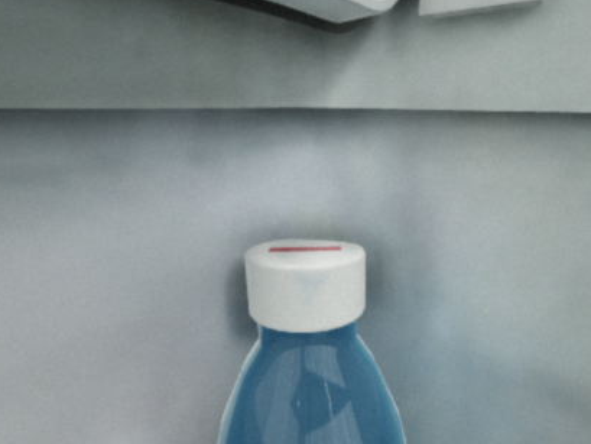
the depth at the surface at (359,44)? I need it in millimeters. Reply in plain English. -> Approximately 84 mm.
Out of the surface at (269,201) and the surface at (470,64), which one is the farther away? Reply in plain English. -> That's the surface at (269,201).
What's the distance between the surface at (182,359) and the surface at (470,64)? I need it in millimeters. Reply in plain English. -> Looks like 96 mm.
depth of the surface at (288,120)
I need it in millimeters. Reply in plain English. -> 102 mm or so.
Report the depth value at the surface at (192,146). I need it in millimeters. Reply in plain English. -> Close to 94 mm.
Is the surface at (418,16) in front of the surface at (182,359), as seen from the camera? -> Yes
